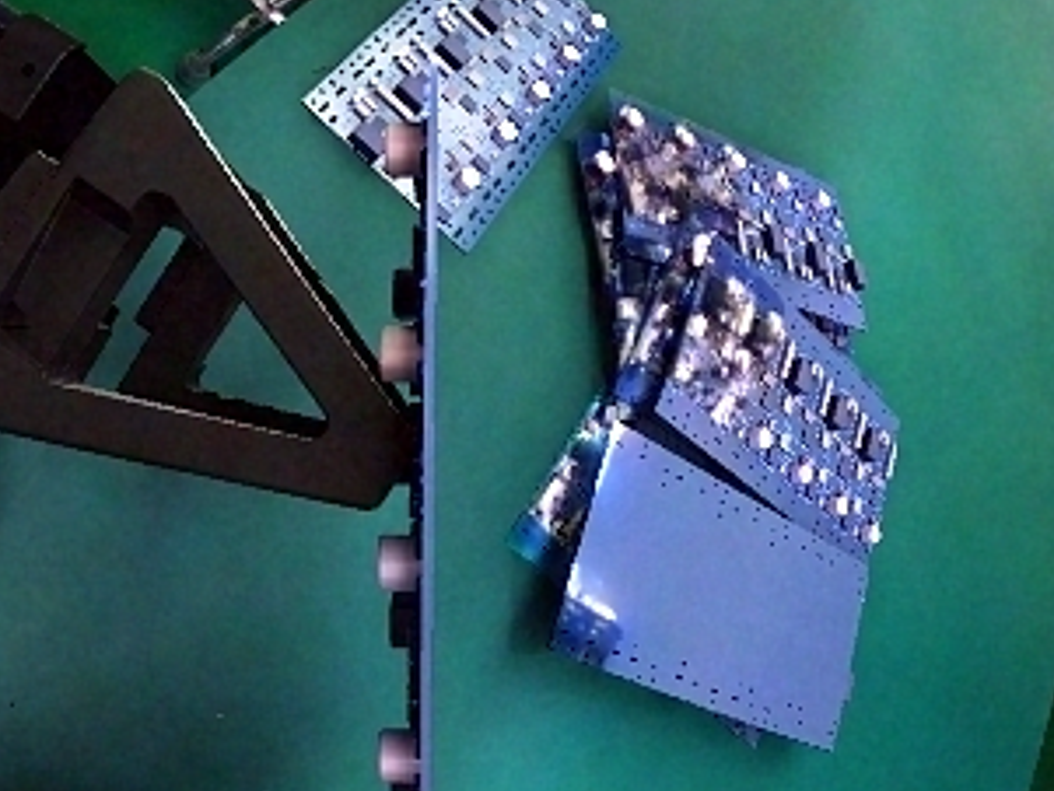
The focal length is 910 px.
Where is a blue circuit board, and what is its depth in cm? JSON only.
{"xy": [519, 33], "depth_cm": 47.4}
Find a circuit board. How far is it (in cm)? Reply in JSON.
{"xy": [414, 771], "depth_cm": 15.2}
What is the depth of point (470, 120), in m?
0.439
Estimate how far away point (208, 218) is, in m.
0.142
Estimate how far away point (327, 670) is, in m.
0.336
